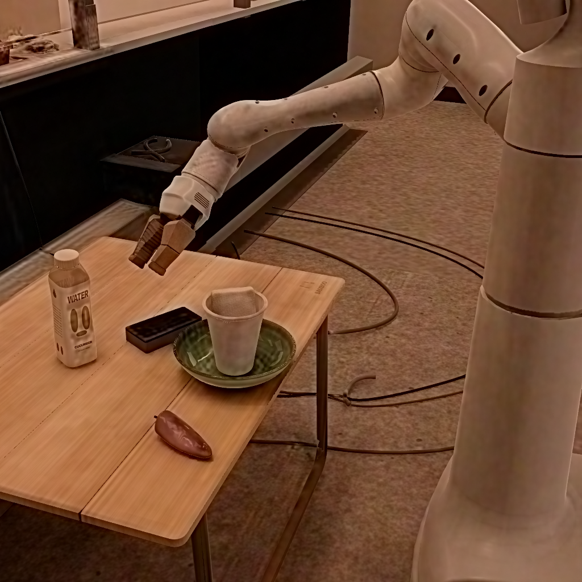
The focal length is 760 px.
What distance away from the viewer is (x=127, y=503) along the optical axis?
3.277 ft

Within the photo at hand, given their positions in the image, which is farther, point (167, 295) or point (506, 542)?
point (167, 295)

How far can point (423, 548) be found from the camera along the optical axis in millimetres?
1237

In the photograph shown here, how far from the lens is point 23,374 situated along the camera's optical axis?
1.261 meters

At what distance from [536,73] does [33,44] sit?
4.707 feet

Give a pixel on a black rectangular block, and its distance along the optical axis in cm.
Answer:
(138, 333), 133.8 cm

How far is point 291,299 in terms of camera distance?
153.1 centimetres

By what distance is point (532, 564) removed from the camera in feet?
3.661

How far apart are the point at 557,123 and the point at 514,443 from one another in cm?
45.6

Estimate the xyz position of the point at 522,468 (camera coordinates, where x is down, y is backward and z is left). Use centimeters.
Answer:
(25.8, -110.2, -33.6)

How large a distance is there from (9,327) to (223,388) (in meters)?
0.444

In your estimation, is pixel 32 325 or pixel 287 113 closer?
pixel 287 113

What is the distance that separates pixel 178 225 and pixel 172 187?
83 millimetres

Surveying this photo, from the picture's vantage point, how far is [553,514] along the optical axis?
1.154m

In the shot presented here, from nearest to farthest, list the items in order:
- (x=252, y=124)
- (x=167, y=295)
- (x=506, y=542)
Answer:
(x=506, y=542) → (x=252, y=124) → (x=167, y=295)

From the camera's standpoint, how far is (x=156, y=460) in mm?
1079

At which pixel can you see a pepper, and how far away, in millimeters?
[196,445], 1075 millimeters

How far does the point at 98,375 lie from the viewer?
1.265m

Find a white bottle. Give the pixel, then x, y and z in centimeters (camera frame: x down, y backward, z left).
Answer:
[75, 313], at (3.7, -124.0, 35.1)

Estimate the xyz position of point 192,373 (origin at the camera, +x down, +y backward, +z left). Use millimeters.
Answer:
(131, -1201, 156)

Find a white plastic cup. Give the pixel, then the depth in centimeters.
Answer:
[238,335], 120.9 centimeters
